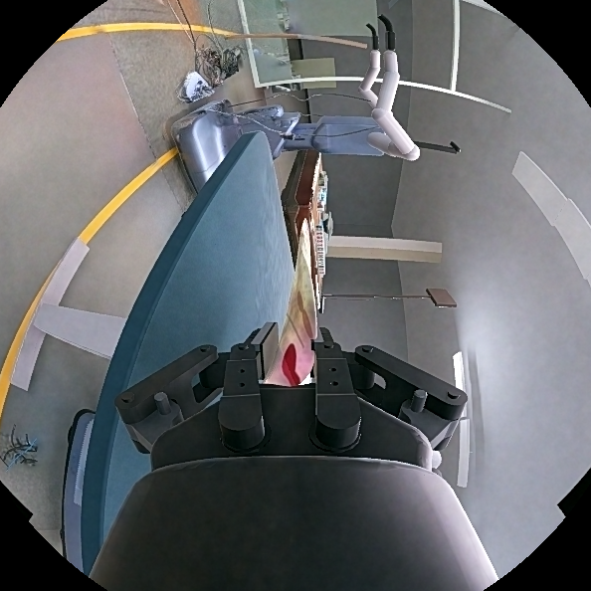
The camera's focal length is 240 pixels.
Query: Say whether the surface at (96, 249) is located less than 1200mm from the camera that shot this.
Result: Yes.
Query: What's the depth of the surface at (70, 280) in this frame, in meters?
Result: 0.56m.
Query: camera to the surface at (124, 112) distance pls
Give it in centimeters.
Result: 65cm.
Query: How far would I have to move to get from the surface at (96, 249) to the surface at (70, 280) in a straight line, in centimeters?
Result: 18cm.
